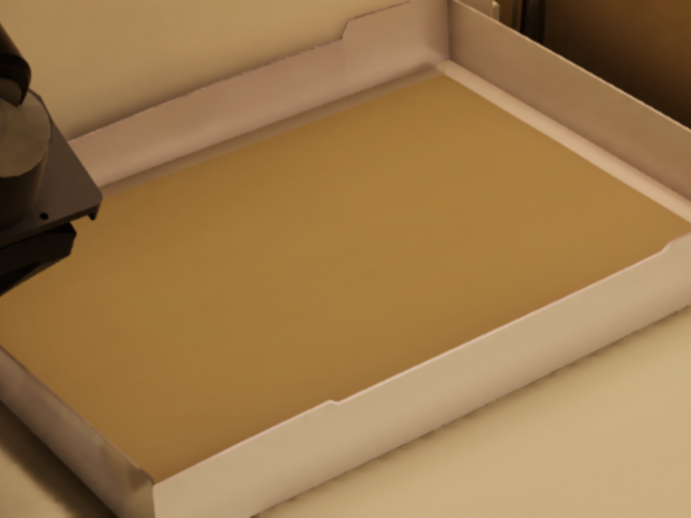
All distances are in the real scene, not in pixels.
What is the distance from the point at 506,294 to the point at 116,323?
201mm

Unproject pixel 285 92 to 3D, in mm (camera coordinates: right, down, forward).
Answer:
(-35, -98, 1275)

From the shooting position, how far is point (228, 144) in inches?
49.33

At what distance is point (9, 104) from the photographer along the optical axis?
34.85 inches

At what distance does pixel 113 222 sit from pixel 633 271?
11.40 inches

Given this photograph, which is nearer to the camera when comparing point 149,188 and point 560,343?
point 560,343

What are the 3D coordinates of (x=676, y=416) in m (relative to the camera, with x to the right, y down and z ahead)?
(0.159, 0.076, 1.044)

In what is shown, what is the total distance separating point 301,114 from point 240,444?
36.6cm

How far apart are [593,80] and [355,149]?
0.462 ft

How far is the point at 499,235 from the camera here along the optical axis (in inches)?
45.97

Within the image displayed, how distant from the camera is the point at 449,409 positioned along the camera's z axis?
3.390ft

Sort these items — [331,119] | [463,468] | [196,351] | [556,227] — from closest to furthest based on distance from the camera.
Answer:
1. [463,468]
2. [196,351]
3. [556,227]
4. [331,119]

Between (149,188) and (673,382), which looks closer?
(673,382)

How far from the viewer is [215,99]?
124.8 centimetres

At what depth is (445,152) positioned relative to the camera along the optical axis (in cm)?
124.2

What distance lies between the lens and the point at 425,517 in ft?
3.222

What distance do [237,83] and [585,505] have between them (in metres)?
0.382

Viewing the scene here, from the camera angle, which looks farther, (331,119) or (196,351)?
(331,119)

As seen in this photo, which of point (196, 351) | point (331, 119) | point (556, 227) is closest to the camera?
point (196, 351)

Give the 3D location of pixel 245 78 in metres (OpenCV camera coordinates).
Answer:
(-0.058, -0.104, 1.257)

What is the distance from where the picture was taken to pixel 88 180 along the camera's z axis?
3.275 feet

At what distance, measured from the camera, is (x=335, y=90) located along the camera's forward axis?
4.251 feet

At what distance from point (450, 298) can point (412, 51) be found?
25.1cm
